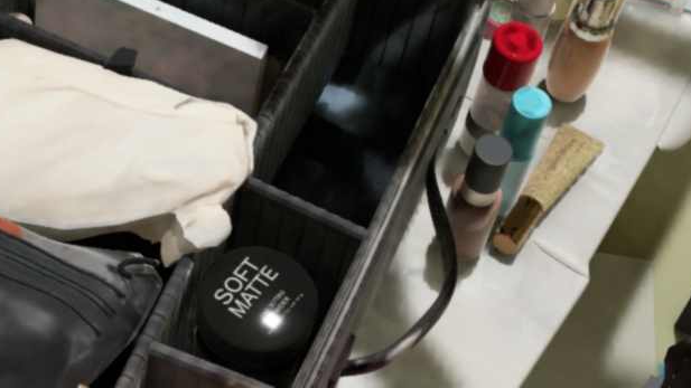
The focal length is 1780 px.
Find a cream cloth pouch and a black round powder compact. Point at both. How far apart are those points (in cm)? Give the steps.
Cream cloth pouch: pixel (49, 122), depth ≈ 114.6 cm
Black round powder compact: pixel (241, 302), depth ≈ 111.2 cm
Difference in the image plane ≈ 16.7 cm
Depth difference = 114.6 − 111.2 = 3.4 cm
Distance = √(difference in the image plane² + depth difference²) = √(16.7² + 3.4²) = 17.0 cm
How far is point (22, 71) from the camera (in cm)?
117.5
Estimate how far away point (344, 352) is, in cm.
112.1
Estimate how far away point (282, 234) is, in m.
1.181
